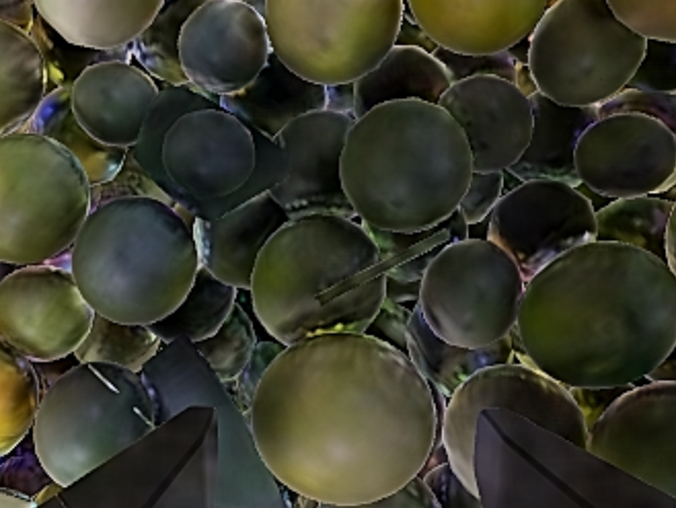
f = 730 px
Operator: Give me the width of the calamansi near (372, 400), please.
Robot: 2.7 centimetres
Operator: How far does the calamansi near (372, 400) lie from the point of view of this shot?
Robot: 10.2 centimetres
